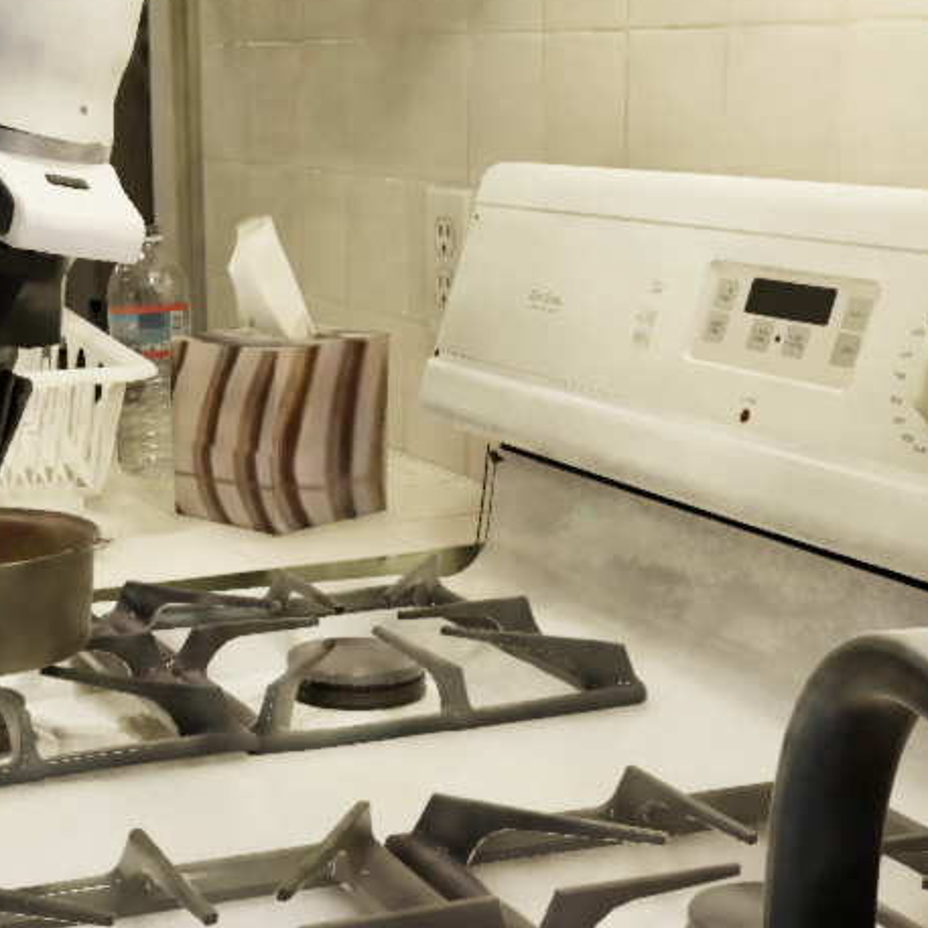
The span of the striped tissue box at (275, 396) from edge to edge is 0.15 meters.
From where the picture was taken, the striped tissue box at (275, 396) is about 1.40 meters away.
